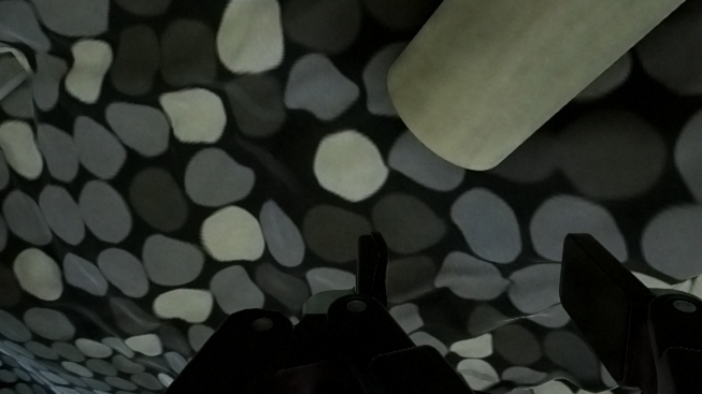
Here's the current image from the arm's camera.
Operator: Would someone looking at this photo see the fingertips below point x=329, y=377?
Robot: No.
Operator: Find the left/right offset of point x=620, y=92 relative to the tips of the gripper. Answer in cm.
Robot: Right by 7.1 centimetres.
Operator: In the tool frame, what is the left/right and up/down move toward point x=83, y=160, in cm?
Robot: Left by 20.5 centimetres / down by 3.1 centimetres.
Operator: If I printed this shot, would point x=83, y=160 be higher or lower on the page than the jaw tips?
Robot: Higher.
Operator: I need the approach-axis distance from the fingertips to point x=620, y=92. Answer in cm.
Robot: 7.2 centimetres.
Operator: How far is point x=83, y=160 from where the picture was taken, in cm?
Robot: 37.9 centimetres.
